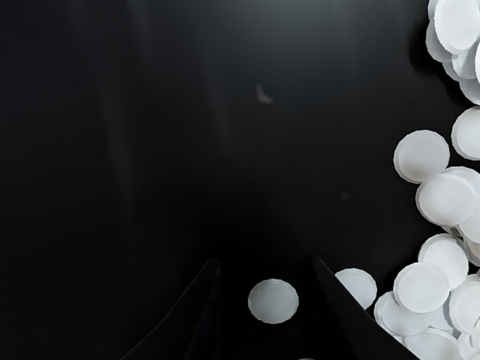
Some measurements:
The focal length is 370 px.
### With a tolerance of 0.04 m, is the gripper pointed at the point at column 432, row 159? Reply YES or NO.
NO

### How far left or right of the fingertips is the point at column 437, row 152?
4.8 cm right

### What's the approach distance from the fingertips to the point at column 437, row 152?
1.3 cm

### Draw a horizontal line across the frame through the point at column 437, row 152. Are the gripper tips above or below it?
below

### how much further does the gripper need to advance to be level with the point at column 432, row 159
1.3 cm

